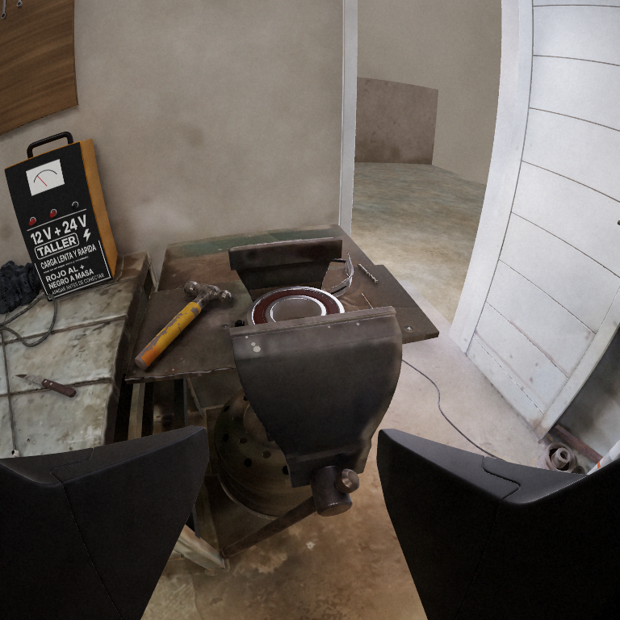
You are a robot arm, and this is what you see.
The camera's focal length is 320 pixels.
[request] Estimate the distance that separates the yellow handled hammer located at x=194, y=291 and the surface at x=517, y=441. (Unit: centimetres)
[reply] Approximately 155.5 cm.
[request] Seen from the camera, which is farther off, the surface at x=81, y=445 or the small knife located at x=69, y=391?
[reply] The small knife located at x=69, y=391.
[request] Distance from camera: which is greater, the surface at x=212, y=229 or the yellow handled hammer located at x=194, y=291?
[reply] The surface at x=212, y=229.
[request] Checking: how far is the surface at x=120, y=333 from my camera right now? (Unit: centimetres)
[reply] Approximately 60.0 cm.
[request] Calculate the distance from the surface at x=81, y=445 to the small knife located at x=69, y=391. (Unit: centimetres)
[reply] Approximately 12.3 cm.
